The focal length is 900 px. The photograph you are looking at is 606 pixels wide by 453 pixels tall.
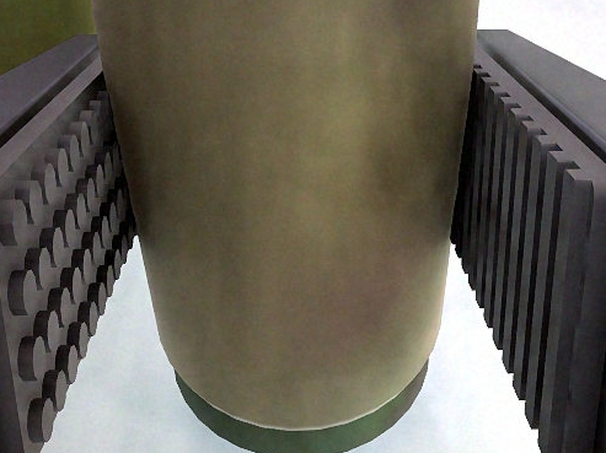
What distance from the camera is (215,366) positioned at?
0.106 metres

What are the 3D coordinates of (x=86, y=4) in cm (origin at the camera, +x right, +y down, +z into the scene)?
(-3.6, -3.7, 15.1)

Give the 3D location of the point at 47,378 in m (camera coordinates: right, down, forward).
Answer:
(-0.019, 0.012, 0.068)

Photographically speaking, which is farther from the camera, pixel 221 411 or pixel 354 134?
pixel 221 411

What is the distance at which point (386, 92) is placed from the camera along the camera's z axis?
0.251ft

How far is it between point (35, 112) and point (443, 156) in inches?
1.53

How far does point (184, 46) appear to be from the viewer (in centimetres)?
7.3

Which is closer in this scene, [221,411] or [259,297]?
[259,297]

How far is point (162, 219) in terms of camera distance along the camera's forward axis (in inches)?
3.61

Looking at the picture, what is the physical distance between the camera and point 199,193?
0.084 metres

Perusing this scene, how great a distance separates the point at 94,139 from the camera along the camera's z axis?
0.082 metres

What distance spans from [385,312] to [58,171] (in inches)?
1.68

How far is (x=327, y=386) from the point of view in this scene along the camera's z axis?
4.12 inches

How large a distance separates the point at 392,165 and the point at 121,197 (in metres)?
0.030

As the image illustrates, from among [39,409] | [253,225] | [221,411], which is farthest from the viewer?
[221,411]

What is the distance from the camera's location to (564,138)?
6.6cm

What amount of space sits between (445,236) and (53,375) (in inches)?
1.93

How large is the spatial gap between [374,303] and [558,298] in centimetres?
3.7

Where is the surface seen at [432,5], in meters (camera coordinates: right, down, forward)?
(0.011, -0.018, 0.074)

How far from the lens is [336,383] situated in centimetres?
10.5

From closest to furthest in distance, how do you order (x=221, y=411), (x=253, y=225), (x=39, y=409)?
(x=39, y=409)
(x=253, y=225)
(x=221, y=411)

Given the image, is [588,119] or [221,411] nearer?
[588,119]
